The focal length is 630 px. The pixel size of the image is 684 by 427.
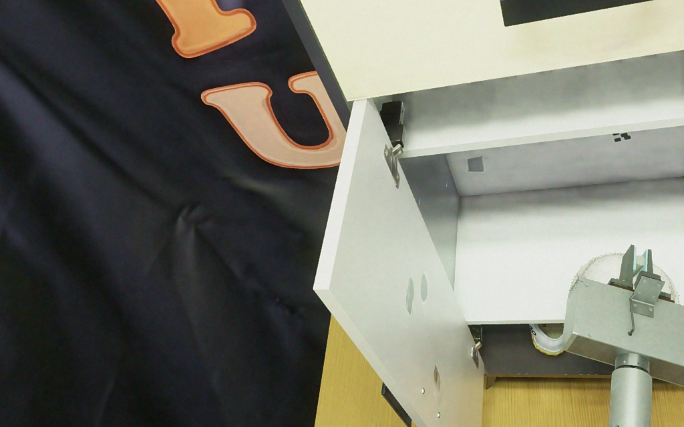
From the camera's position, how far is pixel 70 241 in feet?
4.262

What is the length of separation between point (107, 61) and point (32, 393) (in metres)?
0.649

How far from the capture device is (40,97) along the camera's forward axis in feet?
4.161

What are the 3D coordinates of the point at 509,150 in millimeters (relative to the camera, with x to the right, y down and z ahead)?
(307, -115, 1153)

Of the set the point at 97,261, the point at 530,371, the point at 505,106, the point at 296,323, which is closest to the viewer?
the point at 505,106

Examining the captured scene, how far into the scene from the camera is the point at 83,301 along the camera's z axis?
1295 millimetres

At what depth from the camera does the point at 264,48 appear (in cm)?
120.6

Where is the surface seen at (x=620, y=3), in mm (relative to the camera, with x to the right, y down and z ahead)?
(222, -169, 505)

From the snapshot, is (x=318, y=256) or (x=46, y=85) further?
(x=318, y=256)

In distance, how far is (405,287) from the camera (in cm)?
78.1

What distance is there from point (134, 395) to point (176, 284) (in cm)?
28.6

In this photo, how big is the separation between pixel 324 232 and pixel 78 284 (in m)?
0.678

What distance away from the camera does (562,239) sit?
1.150 metres

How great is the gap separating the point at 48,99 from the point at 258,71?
43.5 cm

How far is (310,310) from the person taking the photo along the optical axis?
6.698 feet

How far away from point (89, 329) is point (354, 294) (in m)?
0.883

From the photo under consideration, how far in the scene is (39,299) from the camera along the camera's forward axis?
119.9 centimetres

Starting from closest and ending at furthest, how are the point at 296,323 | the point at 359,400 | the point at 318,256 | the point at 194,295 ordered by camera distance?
the point at 359,400
the point at 194,295
the point at 318,256
the point at 296,323

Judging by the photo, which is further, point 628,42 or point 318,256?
point 318,256

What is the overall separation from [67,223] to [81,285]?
0.132m

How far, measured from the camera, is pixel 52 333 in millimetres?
1216

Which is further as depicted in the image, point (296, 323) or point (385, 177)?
point (296, 323)

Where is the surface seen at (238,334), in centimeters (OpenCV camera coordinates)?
(-29.3, 34.4, 179.4)
